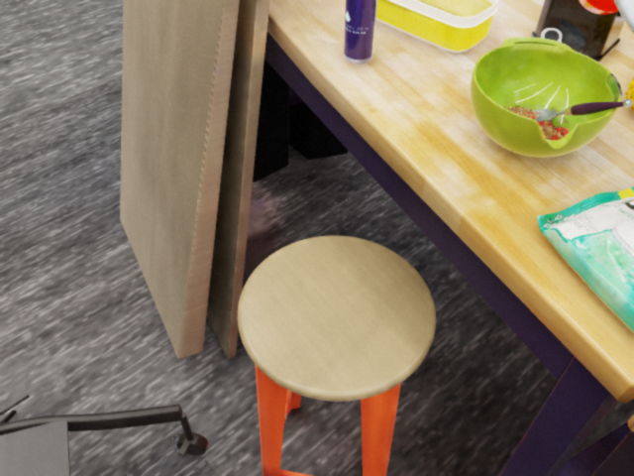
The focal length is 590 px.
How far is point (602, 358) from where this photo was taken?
1.943 ft

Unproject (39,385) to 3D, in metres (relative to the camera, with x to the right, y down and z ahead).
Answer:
(-0.777, 0.411, 1.638)

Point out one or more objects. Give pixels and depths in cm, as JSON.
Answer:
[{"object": "pump bottle", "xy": [357, 48], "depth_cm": 92.3}, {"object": "utensil", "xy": [581, 109], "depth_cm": 75.1}, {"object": "green bowl", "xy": [551, 72], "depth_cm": 83.9}, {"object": "stool", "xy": [316, 344], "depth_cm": 94.9}]

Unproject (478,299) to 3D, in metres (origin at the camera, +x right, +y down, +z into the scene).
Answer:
(0.510, 0.195, 1.845)

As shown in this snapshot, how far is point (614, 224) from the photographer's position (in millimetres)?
652

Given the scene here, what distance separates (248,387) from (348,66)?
3.305 feet

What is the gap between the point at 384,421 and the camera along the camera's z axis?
1.018 metres

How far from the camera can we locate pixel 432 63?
952 millimetres

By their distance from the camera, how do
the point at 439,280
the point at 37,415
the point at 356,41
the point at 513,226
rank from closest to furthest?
1. the point at 513,226
2. the point at 356,41
3. the point at 37,415
4. the point at 439,280

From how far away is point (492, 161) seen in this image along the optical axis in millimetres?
790

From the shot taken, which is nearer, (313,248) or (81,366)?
(313,248)

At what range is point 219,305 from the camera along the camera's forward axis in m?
1.637

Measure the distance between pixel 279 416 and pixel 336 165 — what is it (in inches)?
53.96

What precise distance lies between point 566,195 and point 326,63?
16.94 inches

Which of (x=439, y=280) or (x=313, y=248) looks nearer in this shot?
(x=313, y=248)

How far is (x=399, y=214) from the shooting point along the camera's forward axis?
210.4cm

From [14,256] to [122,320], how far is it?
0.495m

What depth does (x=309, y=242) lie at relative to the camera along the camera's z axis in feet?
3.615
